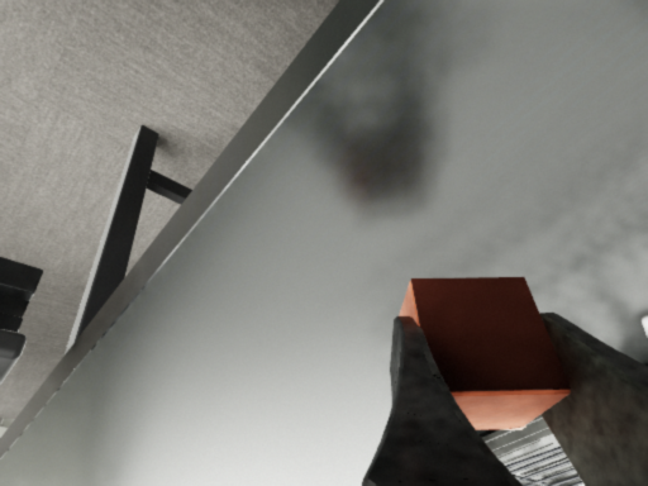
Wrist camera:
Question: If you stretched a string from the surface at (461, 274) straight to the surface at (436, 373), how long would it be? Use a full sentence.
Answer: From the surface at (461, 274) to the surface at (436, 373) it is 0.101 meters.

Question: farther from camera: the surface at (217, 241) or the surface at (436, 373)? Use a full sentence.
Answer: When the surface at (217, 241) and the surface at (436, 373) are compared by camera distance, the farther is the surface at (217, 241).

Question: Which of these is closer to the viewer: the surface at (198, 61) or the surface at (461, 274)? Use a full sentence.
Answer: Out of the surface at (198, 61) and the surface at (461, 274), closest to the camera is the surface at (461, 274).

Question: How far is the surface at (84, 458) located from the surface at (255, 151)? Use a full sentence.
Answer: A string stretched from the surface at (84, 458) to the surface at (255, 151) would measure 0.261 meters.

